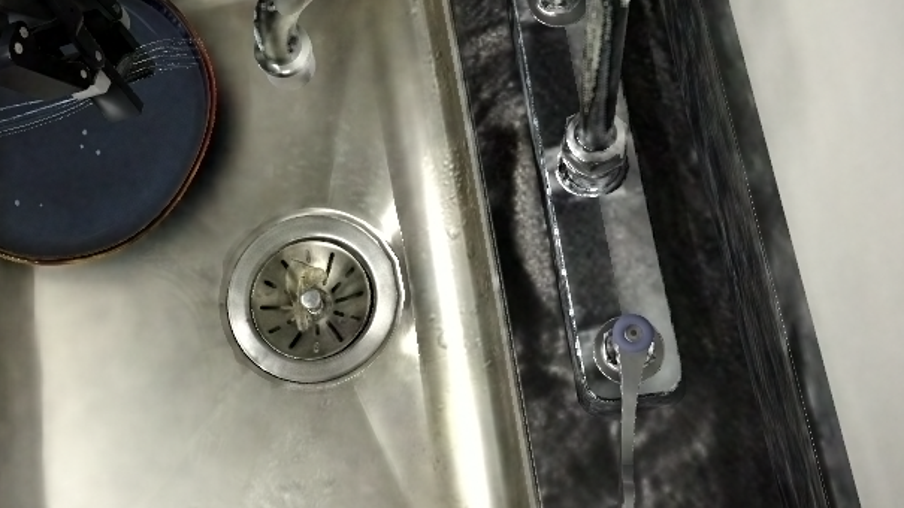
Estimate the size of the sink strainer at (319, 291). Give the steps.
True size ~ 8.3 cm
Edge pixels: (268, 343), (354, 257)
Apparent size = sqrt((354 - 268)**2 + (343 - 257)**2) = 122 px
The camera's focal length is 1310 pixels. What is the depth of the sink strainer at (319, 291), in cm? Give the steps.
Distance from the camera = focal length * true size / apparent size = 1310 * 8.3 / 122 = 89.1 cm
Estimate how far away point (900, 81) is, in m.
0.41
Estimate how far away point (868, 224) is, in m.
0.47
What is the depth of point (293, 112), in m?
0.93
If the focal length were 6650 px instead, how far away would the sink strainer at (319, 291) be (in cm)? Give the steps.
Distance from the camera = focal length * true size / apparent size = 6650 * 8.3 / 122 = 452.4 cm
